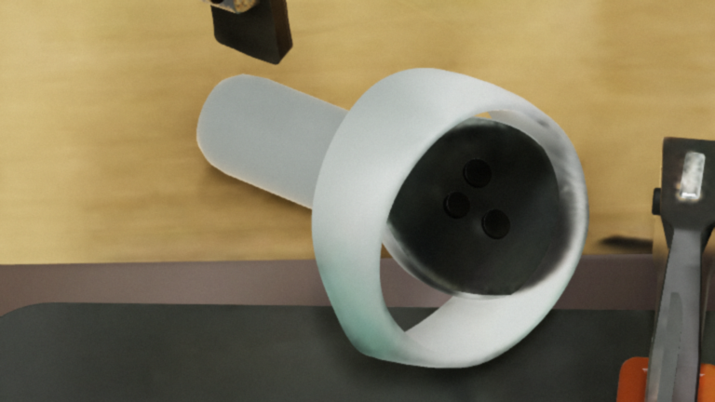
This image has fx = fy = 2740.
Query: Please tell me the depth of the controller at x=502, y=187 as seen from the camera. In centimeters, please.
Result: 80.3
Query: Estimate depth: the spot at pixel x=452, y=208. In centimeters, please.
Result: 79.3
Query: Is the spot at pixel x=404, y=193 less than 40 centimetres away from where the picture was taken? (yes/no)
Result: no
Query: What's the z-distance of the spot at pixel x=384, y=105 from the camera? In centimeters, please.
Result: 77.6
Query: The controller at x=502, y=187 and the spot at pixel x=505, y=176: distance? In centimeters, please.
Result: 0.4
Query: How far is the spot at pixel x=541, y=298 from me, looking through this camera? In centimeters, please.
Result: 79.4
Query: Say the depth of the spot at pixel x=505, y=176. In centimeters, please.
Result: 80.4
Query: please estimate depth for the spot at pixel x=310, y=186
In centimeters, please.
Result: 81.8
